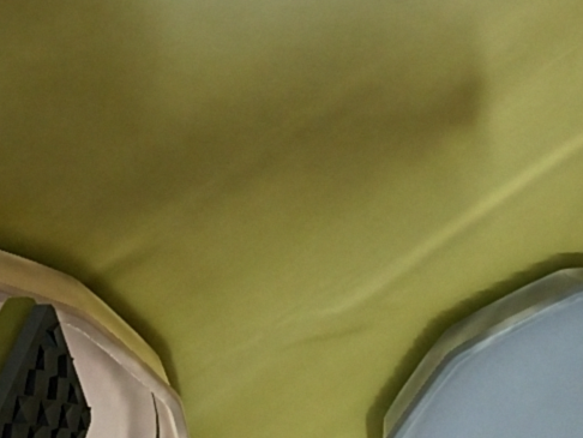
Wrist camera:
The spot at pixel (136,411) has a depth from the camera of 21.4 cm.
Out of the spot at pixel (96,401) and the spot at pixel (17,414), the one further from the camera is the spot at pixel (96,401).
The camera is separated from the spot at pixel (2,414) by 10.8 cm.
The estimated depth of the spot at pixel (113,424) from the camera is 21.4 cm.
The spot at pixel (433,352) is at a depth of 21.6 cm.
